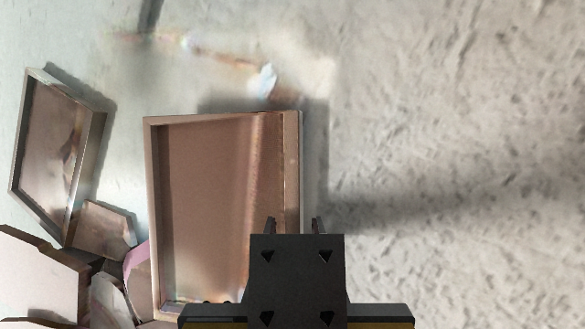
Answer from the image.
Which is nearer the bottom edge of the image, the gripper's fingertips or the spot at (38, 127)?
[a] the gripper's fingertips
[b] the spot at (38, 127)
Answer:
a
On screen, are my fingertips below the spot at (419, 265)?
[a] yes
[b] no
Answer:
b
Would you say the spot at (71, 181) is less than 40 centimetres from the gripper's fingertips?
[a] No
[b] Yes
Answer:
b
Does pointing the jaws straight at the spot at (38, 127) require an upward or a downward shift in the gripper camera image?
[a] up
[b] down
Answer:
a
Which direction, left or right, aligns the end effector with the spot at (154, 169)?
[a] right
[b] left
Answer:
b
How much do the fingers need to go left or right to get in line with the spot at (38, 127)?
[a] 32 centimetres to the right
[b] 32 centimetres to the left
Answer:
b
